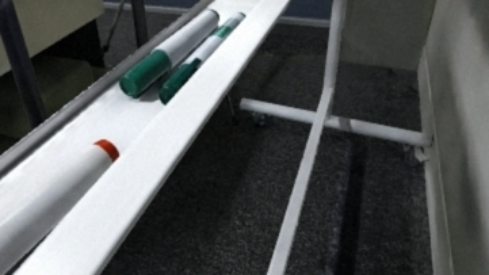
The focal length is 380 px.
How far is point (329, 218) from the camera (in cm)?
95.2
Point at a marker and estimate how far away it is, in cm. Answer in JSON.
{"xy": [42, 207], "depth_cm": 15.7}
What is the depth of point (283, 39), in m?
1.901
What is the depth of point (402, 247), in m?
0.869
